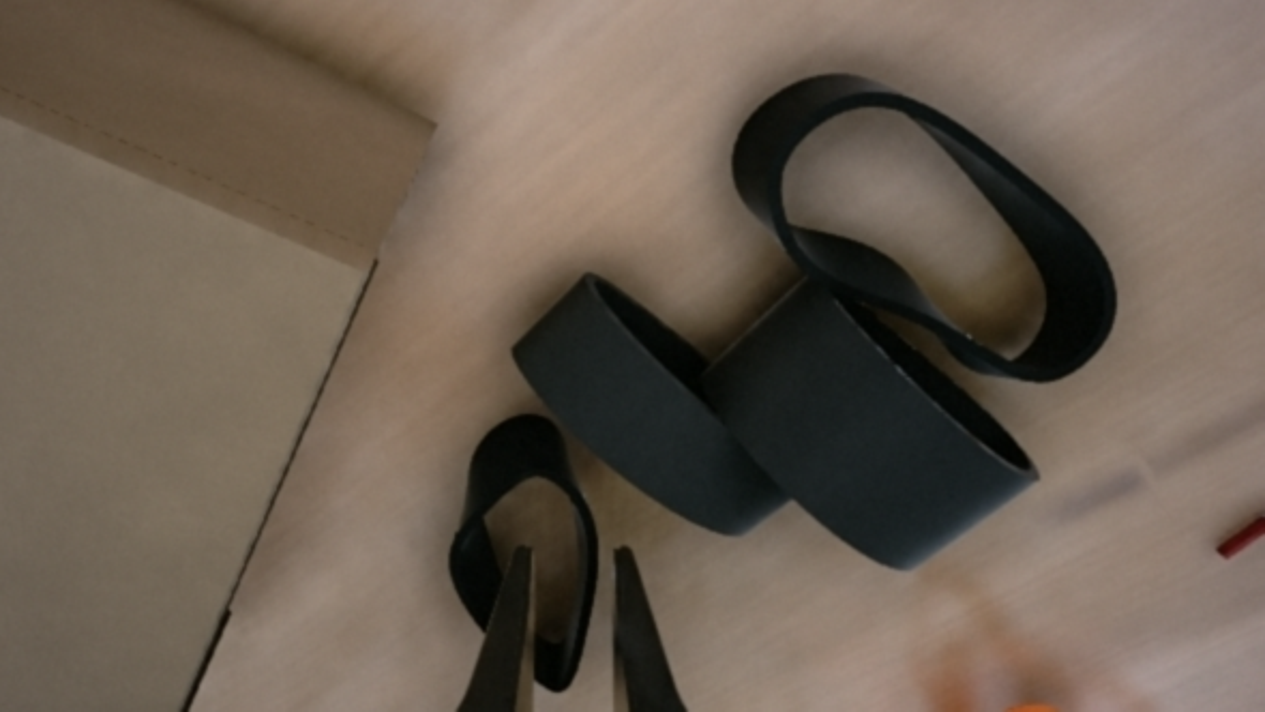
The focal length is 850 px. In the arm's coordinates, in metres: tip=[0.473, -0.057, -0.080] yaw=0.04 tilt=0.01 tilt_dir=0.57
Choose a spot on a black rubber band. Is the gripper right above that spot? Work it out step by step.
Black rubber band: at (534, 436)
Going straight down, the gripper lands at: (573, 521)
Offset right in the picture ~ -0.005 m
Offset up in the picture ~ 0.023 m
Picture right, in the arm's axes = (cos(yaw), sin(yaw)) = (cos(0.04), sin(0.04)) = (0.999, 0.040)
Picture up, in the arm's axes = (-sin(yaw), cos(yaw)) = (-0.040, 0.999)
Move = offset right * picture right + offset up * picture up = -0.005 * (0.999, 0.040) + 0.023 * (-0.040, 0.999) = (-0.006, 0.023) m
New position = tip + move = (0.473, -0.057) + (-0.006, 0.023) = (0.467, -0.034) m
Length of the move = sqrt((-0.006)**2 + 0.023**2) = 0.024 m
Lined up (within 0.02 m)? 0.024 >= 0.02, so no
